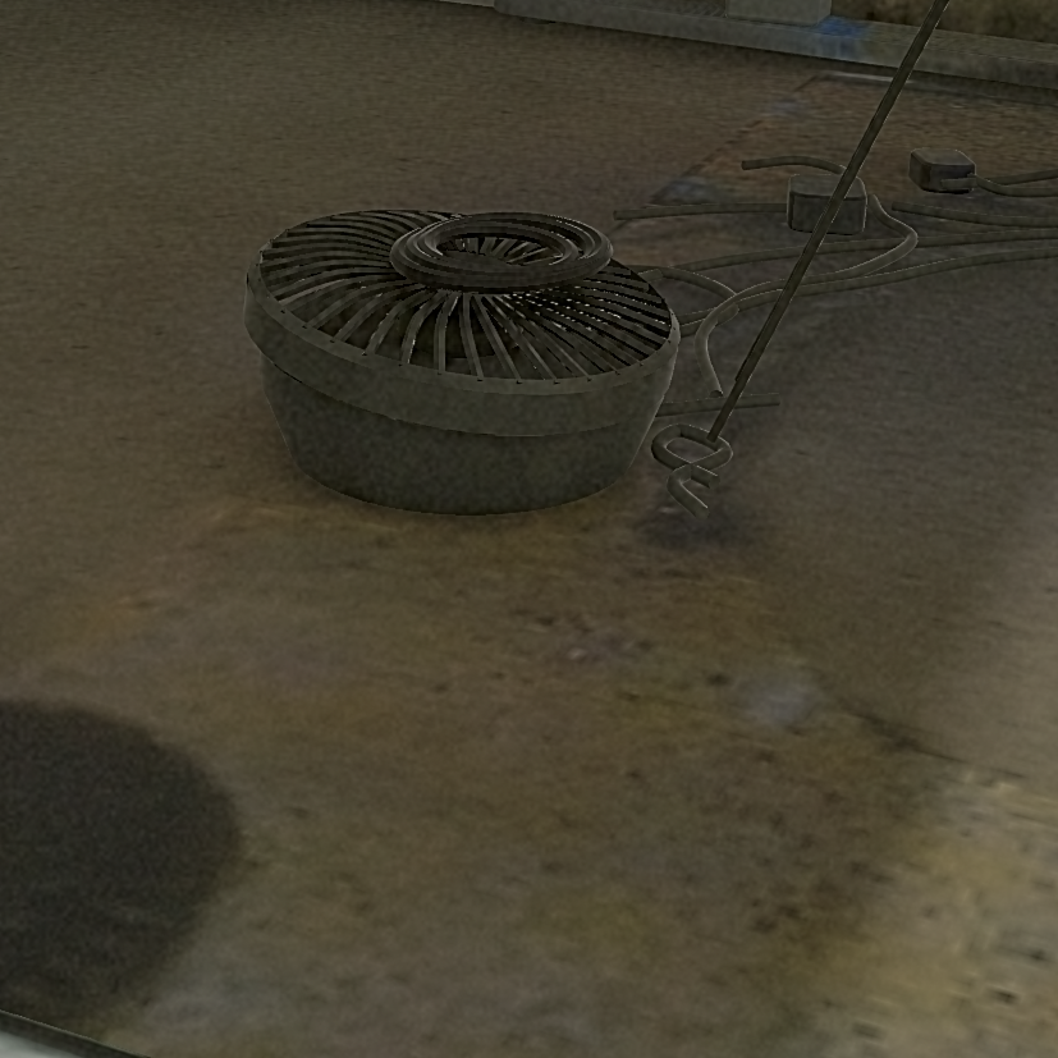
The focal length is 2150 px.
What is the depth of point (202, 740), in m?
0.793
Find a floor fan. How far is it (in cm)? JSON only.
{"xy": [380, 431], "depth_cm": 95.5}
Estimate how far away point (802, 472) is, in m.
1.025
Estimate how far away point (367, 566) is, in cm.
92.7
